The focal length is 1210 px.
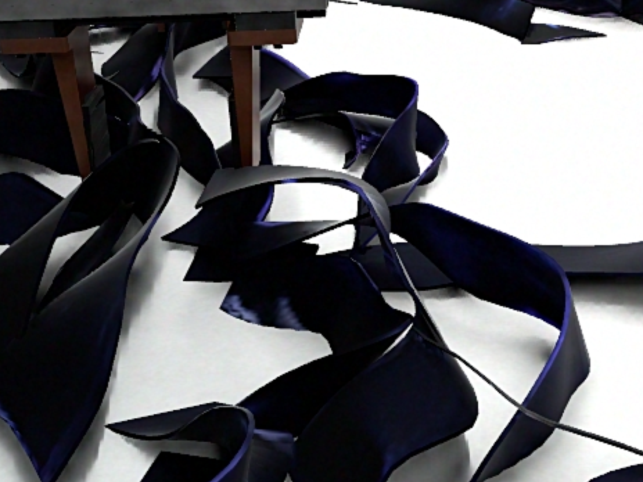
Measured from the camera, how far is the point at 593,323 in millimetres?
440

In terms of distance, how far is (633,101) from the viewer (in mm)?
655

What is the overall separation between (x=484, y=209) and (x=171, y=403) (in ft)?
0.618

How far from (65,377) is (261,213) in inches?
6.06

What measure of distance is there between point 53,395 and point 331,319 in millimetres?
107

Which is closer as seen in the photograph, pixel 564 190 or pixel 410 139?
pixel 564 190

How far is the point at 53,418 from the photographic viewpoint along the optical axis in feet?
1.238

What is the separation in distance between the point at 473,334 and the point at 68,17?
197 mm

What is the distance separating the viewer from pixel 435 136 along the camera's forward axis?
1.980ft

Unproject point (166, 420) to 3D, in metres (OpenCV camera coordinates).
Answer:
(-0.050, 0.058, 0.401)

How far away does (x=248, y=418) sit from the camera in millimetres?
327

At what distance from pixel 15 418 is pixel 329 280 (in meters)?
0.124

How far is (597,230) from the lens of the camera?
1.675 feet

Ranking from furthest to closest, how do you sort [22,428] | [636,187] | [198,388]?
1. [636,187]
2. [198,388]
3. [22,428]

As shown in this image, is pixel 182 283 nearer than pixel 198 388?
No

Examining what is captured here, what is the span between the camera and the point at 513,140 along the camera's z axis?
2.015 feet

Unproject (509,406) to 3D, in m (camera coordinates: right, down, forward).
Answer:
(0.061, 0.054, 0.395)

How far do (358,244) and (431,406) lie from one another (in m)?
0.171

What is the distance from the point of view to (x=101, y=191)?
0.512 m

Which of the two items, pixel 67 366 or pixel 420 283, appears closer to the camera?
pixel 67 366

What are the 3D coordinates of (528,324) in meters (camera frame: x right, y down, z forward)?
(0.076, 0.031, 0.442)

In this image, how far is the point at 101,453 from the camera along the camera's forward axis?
390 mm

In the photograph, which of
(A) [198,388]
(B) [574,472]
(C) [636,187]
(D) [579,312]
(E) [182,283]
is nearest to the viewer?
(B) [574,472]
